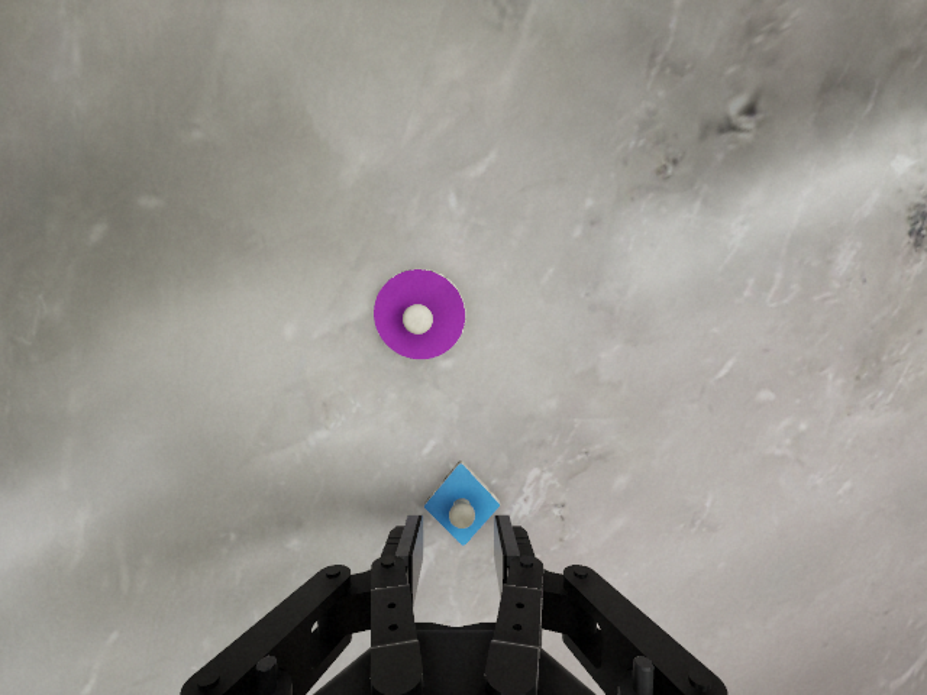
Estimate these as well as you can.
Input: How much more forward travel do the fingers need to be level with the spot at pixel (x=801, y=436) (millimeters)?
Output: I'd say 25 millimeters.
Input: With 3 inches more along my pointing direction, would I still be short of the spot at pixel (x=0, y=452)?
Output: no
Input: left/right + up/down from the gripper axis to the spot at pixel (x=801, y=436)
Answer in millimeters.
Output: You'd move 173 millimeters right and 41 millimeters up.
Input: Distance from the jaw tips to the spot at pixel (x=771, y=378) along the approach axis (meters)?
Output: Still 0.019 meters.
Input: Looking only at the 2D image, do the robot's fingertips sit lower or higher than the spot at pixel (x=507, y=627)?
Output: In the 2D image, the robot's fingertips appear higher than the spot at pixel (x=507, y=627).
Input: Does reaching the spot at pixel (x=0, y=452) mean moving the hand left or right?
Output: Left, judging by the image.
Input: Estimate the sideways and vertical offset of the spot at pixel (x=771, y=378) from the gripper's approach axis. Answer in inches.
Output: Shift 6.0 inches right and 2.8 inches up.
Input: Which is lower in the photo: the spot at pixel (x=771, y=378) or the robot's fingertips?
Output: In the photo, the robot's fingertips appear lower than the spot at pixel (x=771, y=378).
